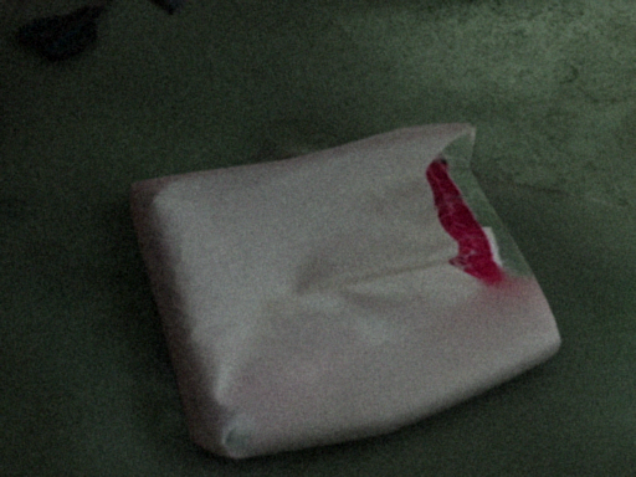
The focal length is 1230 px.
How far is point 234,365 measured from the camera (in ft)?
3.38

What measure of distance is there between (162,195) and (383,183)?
0.22m

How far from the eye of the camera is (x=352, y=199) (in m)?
1.18

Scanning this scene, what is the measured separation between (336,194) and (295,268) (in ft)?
0.36

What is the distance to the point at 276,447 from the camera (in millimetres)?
995

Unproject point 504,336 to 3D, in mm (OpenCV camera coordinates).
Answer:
(158, 83, 1040)

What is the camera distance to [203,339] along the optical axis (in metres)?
1.06

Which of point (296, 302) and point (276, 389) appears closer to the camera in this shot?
point (276, 389)

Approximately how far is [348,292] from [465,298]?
0.10 metres

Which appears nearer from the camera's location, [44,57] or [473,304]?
[473,304]

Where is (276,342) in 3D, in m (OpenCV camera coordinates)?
(-0.035, 0.088, 1.044)

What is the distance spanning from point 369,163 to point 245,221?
0.14m

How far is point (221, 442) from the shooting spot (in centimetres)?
99.4

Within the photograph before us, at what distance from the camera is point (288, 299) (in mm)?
1081

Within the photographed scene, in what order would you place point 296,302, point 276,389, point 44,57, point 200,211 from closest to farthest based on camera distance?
point 276,389 < point 296,302 < point 200,211 < point 44,57

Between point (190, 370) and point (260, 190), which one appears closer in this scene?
point (190, 370)

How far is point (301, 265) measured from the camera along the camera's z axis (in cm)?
111.3

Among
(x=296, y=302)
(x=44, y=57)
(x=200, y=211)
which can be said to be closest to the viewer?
(x=296, y=302)

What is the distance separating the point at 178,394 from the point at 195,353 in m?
0.04

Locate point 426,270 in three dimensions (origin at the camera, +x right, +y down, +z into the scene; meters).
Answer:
(0.097, 0.028, 1.099)

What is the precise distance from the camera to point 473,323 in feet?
3.44

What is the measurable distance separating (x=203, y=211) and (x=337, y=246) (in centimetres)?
14.1

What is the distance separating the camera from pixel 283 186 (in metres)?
1.20
